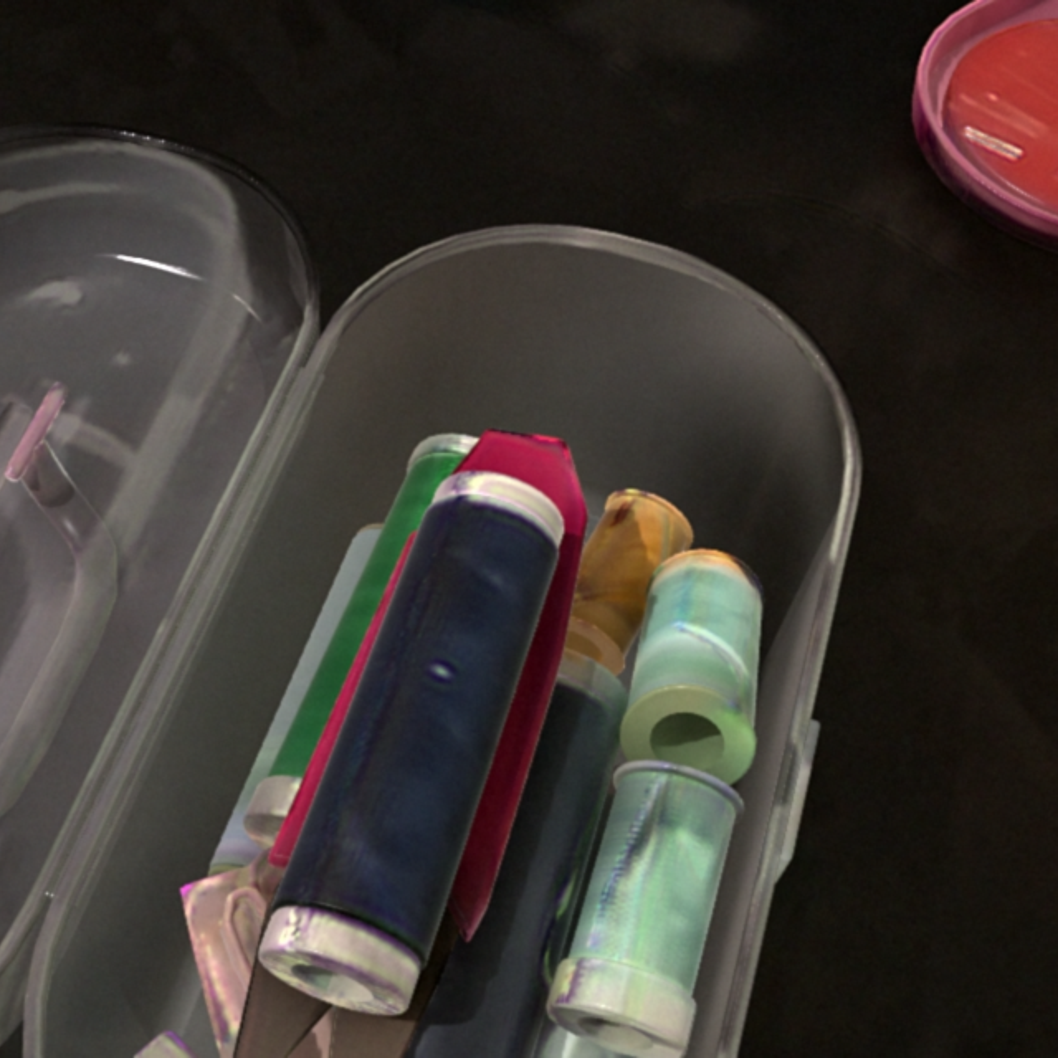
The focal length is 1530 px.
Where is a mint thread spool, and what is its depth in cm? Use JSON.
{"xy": [622, 1005], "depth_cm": 16.3}
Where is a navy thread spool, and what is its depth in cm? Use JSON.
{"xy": [395, 840], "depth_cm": 15.3}
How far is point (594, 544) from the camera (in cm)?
21.8
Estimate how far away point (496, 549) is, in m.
0.171
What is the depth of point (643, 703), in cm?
18.4
